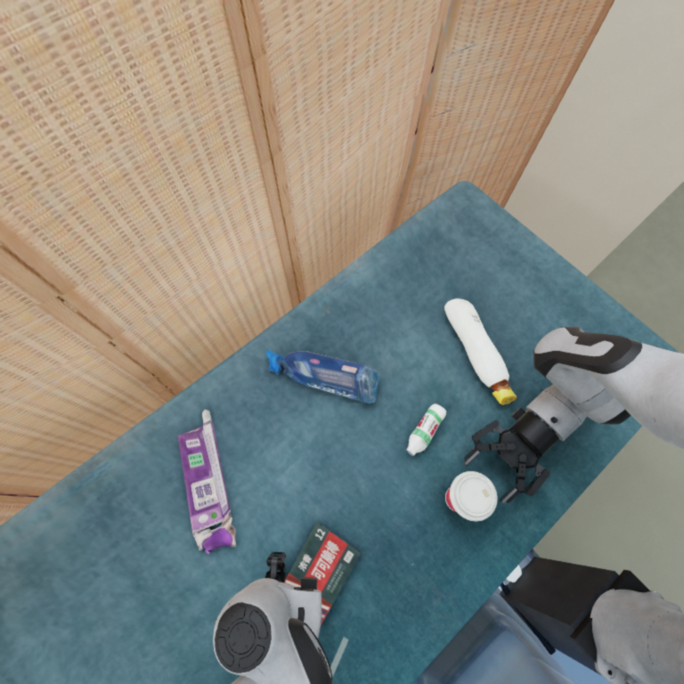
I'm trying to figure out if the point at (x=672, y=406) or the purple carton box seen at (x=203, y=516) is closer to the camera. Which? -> point at (x=672, y=406)
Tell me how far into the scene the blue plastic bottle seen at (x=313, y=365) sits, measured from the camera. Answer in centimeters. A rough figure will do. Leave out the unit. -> 96
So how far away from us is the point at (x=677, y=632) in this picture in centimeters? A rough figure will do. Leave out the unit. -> 66
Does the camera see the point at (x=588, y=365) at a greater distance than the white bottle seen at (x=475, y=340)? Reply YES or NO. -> NO
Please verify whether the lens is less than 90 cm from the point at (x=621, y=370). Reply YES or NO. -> YES
